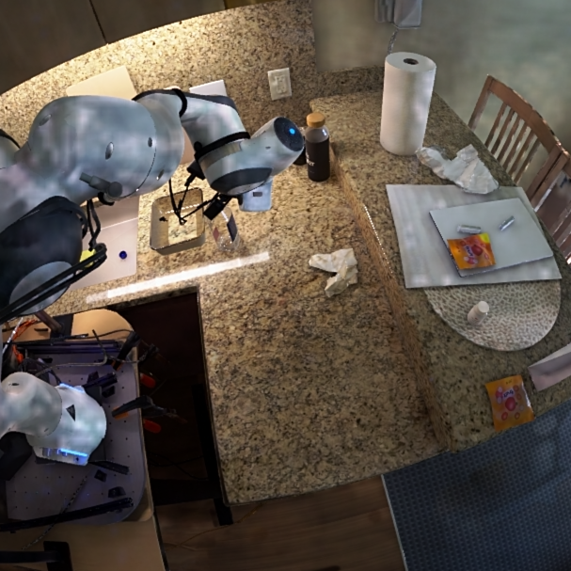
Query: Along the camera's depth axis, how much farther is the crumpled white paper towel at [462, 170] than the round placemat at [521, 307]?
Result: 183mm.
Query: Which is nearest the camera out of the spot at pixel [118, 276] and the clear plastic bottle at [217, 226]?
Result: The clear plastic bottle at [217, 226].
Query: Please tell me the depth of the white sheet at [420, 240] as seen from the camera.
Result: 805mm.
